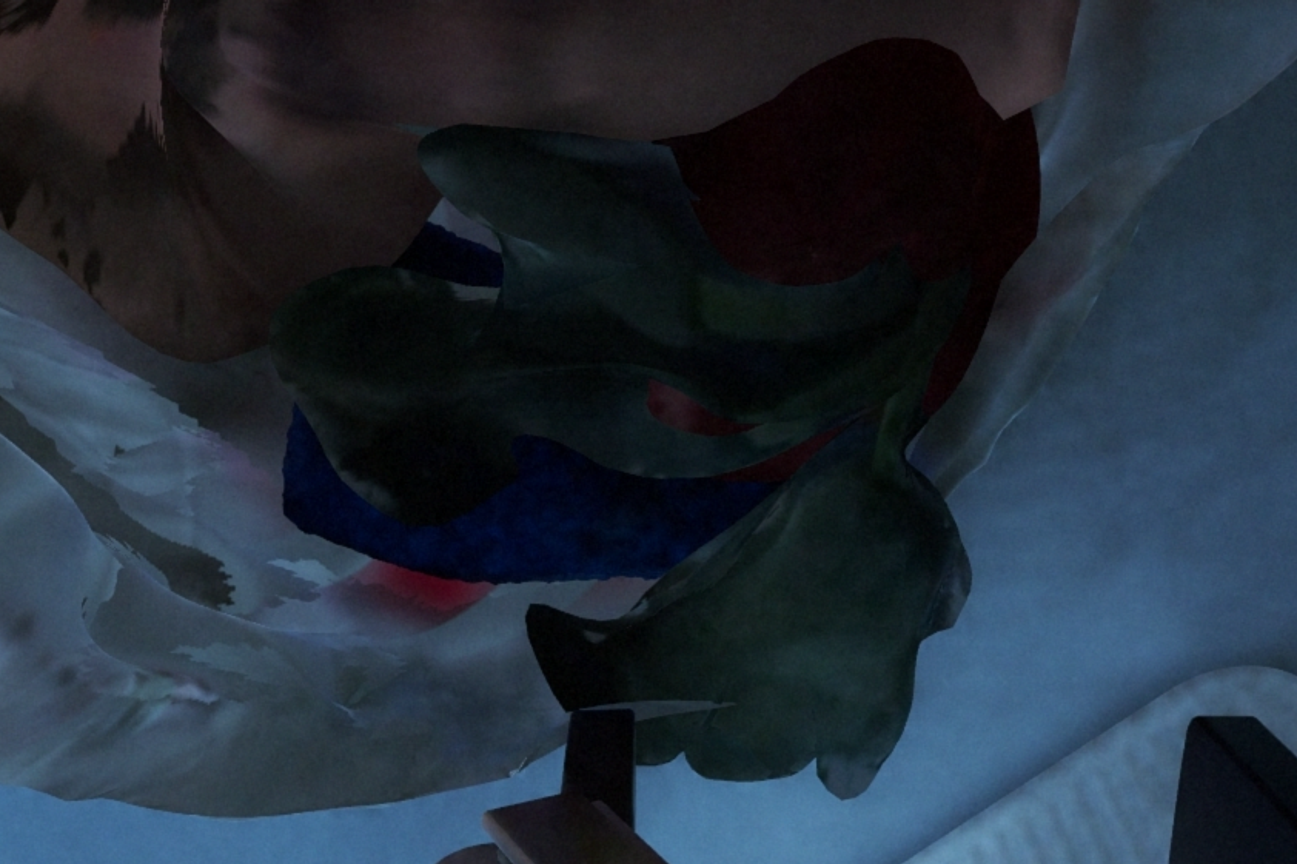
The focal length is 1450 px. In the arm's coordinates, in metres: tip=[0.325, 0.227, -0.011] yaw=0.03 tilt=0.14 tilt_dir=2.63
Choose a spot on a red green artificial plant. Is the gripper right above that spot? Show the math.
Red green artificial plant: at (847, 333)
Spot straight below the gripper: (875, 623)
Offset right in the image ≈ -0.007 m
Offset up in the image ≈ 0.046 m
Image right, in the arm's axes = (cos(yaw), sin(yaw)) = (cos(0.03), sin(0.03)) = (1.000, 0.030)
Image up, in the arm's axes = (-sin(yaw), cos(yaw)) = (-0.030, 1.000)
Move = offset right × image right + offset up × image up = -0.007 × (1.000, 0.030) + 0.046 × (-0.030, 1.000) = (-0.008, 0.046) m
Target = tip + move = (0.325, 0.227) + (-0.008, 0.046) = (0.317, 0.273) m
Distance to move = √((-0.008)² + 0.046²) = 0.047 m
Lined up (within 0.02 m)? 0.047 ≥ 0.02, so no
